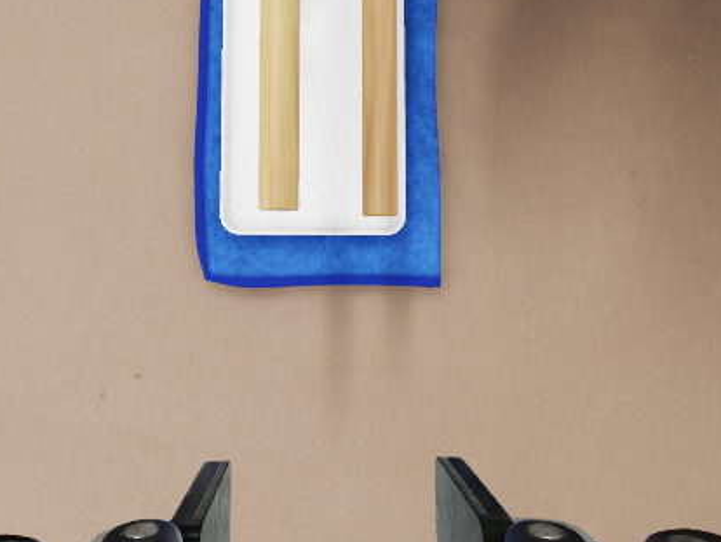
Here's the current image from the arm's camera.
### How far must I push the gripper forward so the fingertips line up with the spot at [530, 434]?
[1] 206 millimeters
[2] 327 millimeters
1

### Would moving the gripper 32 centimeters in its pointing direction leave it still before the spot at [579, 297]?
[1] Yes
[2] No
2

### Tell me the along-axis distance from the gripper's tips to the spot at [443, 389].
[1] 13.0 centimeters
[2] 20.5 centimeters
2

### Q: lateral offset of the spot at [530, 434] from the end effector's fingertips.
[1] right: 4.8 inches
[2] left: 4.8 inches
1

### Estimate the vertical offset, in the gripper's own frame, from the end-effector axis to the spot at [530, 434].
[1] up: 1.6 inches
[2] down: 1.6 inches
2

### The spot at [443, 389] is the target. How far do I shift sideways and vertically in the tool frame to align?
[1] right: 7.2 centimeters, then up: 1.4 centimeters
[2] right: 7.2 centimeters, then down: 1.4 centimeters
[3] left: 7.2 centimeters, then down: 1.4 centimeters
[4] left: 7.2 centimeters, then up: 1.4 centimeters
2

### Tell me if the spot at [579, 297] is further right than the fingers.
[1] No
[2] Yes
2

